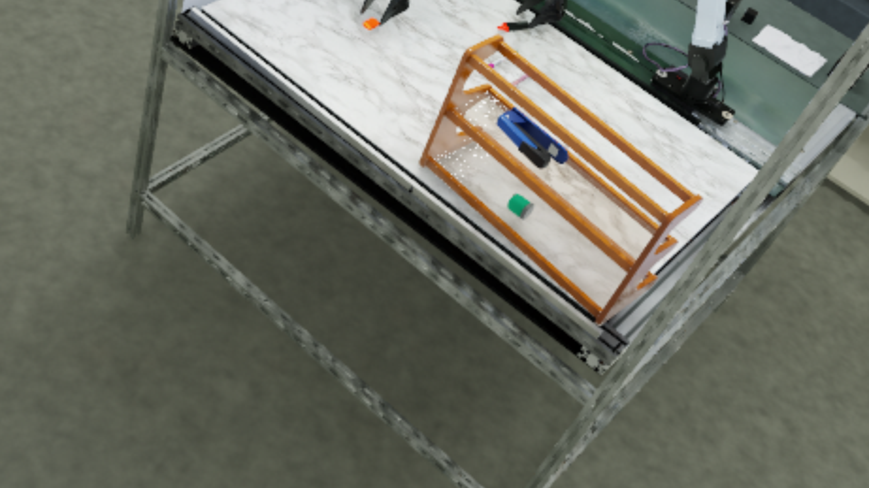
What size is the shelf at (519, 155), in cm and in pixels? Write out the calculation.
True size ≈ 50.5 cm
Opposite edges: (445, 96), (655, 265)
Apparent size = √((655 - 445)² + (265 - 96)²) = 270 px
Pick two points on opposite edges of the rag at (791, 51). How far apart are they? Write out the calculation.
True size ≈ 17.5 cm
Opposite edges: (759, 32), (819, 69)
Apparent size = √((819 - 759)² + (69 - 32)²) = 70 px
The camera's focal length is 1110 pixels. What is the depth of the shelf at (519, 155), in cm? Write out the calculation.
Distance = focal length · true size / apparent size = 1110 · 50.5 / 270 = 207.6 cm
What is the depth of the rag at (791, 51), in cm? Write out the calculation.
Distance = focal length · true size / apparent size = 1110 · 17.5 / 70 = 277.5 cm
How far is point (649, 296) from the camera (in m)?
2.235
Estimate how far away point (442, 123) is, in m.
2.167
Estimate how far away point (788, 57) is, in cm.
282.2
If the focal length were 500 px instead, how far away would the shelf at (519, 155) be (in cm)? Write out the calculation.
Distance = focal length · true size / apparent size = 500 · 50.5 / 270 = 93.5 cm
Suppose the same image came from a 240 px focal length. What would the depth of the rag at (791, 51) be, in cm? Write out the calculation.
Distance = focal length · true size / apparent size = 240 · 17.5 / 70 = 60.0 cm
